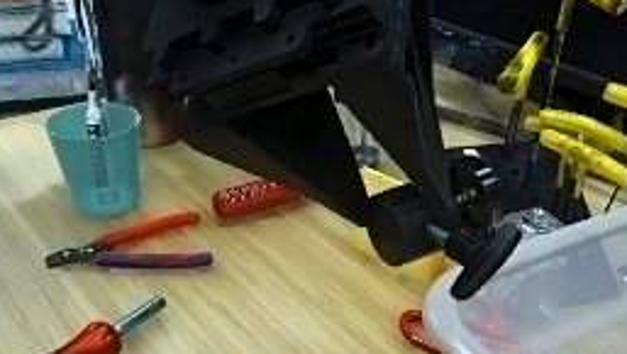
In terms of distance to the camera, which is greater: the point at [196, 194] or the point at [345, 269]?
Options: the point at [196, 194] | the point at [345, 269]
the point at [196, 194]

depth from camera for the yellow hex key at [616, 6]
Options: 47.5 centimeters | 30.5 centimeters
47.5 centimeters

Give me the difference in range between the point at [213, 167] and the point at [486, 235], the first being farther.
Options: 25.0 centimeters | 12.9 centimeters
12.9 centimeters

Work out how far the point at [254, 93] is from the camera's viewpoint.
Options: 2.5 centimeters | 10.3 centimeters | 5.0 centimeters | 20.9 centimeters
20.9 centimeters

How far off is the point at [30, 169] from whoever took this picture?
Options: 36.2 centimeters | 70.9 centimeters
70.9 centimeters

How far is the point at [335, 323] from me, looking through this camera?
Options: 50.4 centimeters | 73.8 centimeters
50.4 centimeters

